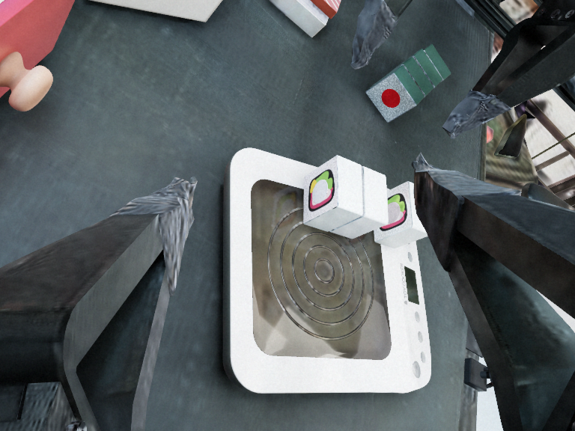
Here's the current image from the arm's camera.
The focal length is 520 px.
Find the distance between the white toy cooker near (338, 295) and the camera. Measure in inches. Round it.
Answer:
~14 in
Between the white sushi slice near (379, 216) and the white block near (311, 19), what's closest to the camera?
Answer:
The white sushi slice
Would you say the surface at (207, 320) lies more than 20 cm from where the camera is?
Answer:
Yes
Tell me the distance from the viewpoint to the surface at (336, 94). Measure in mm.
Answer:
~469 mm
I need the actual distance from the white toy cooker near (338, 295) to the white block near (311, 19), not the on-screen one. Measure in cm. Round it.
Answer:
~25 cm
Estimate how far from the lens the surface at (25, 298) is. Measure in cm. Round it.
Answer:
~8 cm
